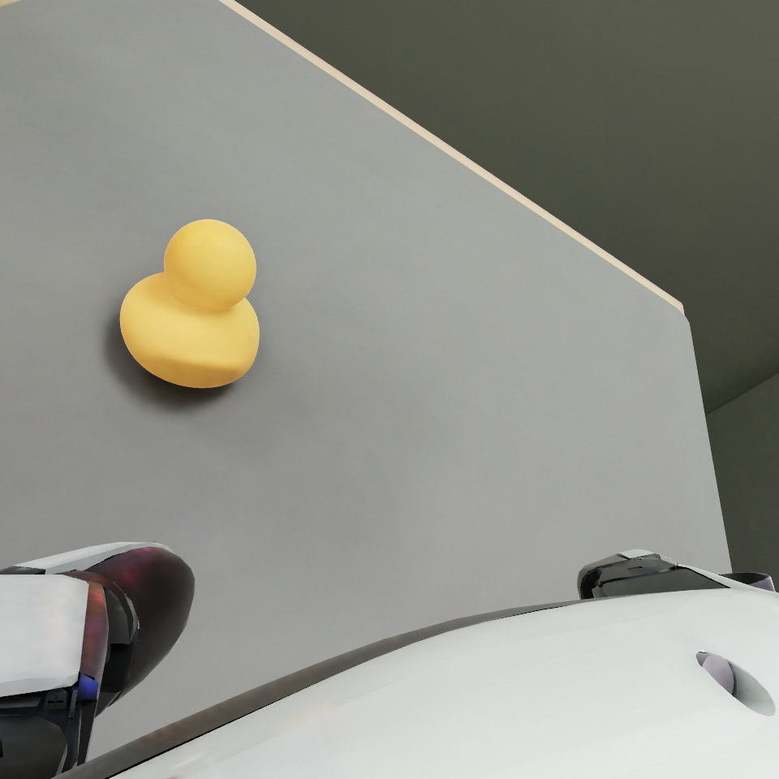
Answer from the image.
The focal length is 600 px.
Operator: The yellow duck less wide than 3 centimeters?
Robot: nope
